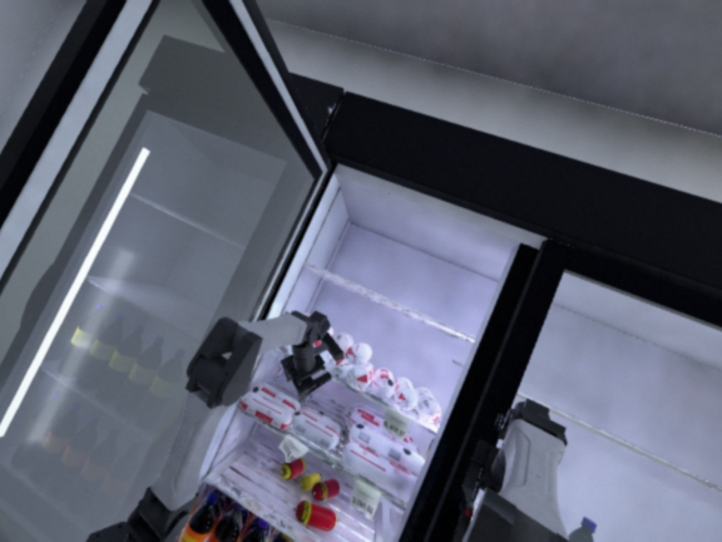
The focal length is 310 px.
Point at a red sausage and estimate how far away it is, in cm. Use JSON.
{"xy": [305, 512], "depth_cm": 101.0}
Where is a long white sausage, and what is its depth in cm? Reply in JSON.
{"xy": [405, 456], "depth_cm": 101.8}
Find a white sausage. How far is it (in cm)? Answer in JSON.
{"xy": [248, 404], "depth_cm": 103.2}
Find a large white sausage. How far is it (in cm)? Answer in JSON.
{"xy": [430, 415], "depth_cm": 97.5}
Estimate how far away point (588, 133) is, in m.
1.538
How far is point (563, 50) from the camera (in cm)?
138.4
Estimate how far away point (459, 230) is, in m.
1.048
